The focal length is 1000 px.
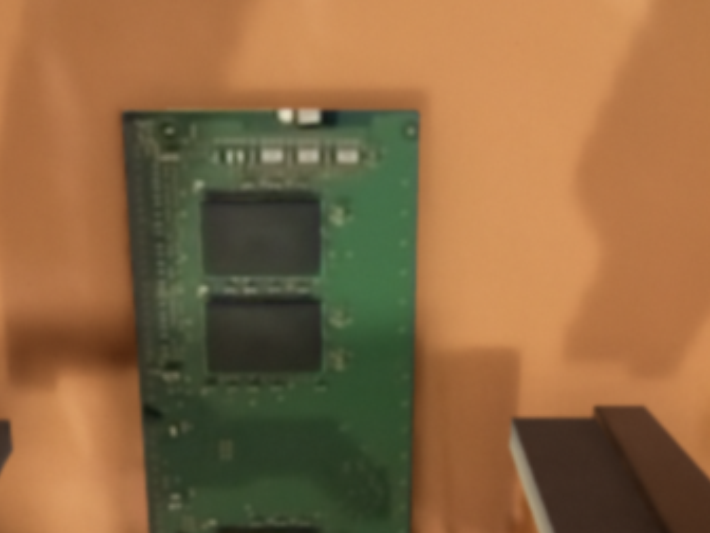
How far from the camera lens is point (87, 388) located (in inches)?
4.13

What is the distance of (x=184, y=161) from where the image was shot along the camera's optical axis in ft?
0.317

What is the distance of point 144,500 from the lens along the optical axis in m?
0.109

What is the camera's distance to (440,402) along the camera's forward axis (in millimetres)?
106

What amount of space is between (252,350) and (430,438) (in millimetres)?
22

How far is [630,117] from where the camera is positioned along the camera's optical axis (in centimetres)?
9.8

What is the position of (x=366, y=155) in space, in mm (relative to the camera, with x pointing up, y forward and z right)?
(11, 97, 1)

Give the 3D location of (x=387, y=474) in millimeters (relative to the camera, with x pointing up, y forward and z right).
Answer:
(-22, 106, 4)

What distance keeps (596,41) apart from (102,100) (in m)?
0.048

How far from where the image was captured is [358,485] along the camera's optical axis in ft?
0.349

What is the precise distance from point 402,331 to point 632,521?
3.6 centimetres

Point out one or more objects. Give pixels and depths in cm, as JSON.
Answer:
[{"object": "green ram module", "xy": [269, 421], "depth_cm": 10.4}]

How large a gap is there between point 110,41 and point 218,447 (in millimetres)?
43

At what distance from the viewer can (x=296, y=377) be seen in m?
0.103

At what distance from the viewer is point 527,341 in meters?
0.104
